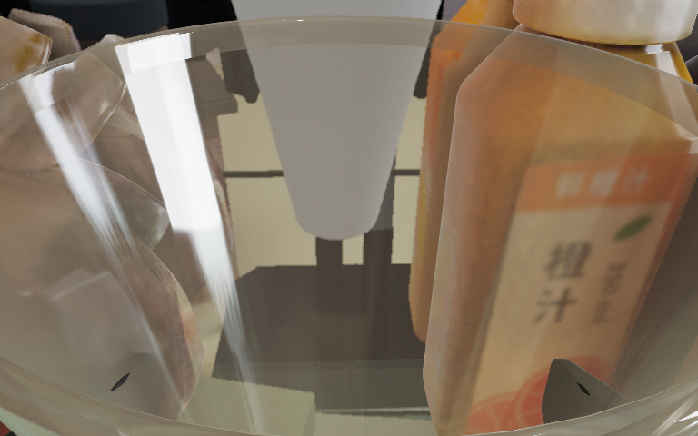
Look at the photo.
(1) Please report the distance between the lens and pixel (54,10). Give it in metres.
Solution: 0.147 metres
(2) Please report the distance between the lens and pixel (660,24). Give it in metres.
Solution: 0.112 metres
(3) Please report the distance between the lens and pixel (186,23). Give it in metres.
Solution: 0.150 metres
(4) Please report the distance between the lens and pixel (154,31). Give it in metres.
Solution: 0.151 metres
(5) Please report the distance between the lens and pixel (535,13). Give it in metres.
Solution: 0.121 metres
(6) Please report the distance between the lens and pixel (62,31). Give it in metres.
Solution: 0.150 metres
